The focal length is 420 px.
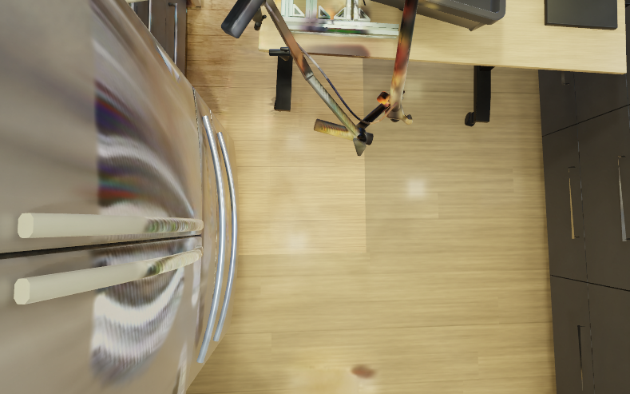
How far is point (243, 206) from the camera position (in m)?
2.17

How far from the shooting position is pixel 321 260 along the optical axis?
7.086 feet

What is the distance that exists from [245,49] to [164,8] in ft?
1.67

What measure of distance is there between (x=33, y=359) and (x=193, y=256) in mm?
398

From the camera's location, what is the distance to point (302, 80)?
2.22 metres

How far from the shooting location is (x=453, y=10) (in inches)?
44.55

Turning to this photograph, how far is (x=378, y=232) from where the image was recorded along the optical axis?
2.18 metres

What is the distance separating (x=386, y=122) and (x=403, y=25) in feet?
4.12

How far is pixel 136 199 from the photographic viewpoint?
0.78 metres

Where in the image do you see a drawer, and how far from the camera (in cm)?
(174, 29), 183.1 cm

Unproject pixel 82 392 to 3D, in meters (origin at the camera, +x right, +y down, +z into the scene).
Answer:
(-0.316, 0.267, 0.608)

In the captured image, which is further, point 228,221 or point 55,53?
point 228,221

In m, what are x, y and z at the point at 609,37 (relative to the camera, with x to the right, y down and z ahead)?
(0.966, -0.524, 1.314)

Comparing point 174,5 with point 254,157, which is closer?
point 174,5

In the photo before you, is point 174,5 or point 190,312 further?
point 174,5

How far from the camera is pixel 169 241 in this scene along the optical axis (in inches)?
38.20

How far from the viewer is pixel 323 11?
1.29 metres

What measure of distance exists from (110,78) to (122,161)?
0.435 ft
